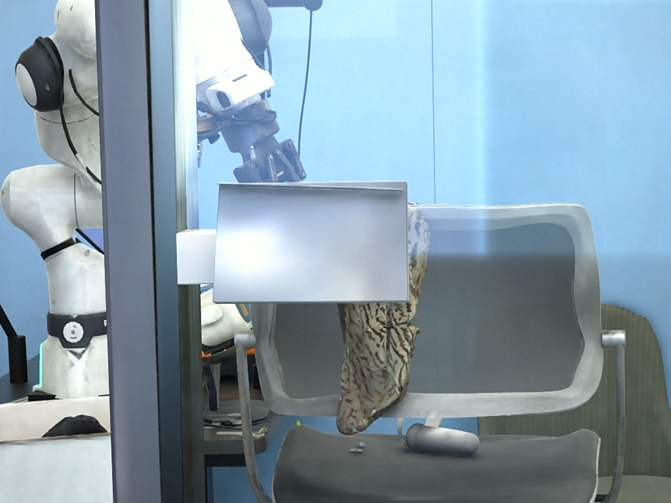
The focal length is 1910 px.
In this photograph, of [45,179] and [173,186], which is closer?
[173,186]

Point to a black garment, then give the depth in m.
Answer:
[82, 420], 2.644 m

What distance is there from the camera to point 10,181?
3.18 metres

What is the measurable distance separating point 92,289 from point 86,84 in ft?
1.38

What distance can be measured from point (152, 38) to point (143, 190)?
16.4 cm

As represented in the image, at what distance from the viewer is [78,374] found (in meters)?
3.20

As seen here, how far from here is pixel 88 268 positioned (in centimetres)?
318.8

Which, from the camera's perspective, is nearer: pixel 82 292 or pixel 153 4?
pixel 153 4

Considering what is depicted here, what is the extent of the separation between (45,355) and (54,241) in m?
0.20

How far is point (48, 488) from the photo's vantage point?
2662mm

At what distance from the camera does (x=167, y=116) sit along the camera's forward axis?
2.04 meters

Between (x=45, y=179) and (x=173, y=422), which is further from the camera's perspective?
(x=45, y=179)

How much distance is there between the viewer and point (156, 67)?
2040 mm

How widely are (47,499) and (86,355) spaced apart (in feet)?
1.84

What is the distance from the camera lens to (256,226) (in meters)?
2.02

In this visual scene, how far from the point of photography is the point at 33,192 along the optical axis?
3168mm

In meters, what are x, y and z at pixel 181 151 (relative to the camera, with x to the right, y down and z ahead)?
(-0.168, -0.109, 2.078)

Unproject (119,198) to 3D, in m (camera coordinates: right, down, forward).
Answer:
(-0.233, -0.057, 2.063)
